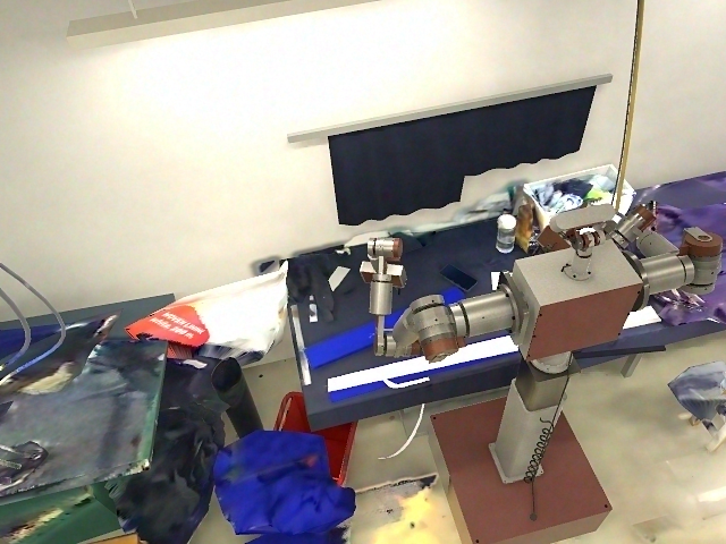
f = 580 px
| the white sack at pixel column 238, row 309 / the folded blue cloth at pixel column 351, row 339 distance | 1.5 feet. |
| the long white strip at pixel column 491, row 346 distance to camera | 7.5 feet. |
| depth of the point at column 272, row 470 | 7.8 feet. |
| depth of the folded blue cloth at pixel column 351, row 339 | 7.7 feet. |
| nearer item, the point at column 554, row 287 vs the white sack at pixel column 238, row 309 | The point at column 554, row 287. |
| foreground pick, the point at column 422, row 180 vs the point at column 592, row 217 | The point at column 592, row 217. |
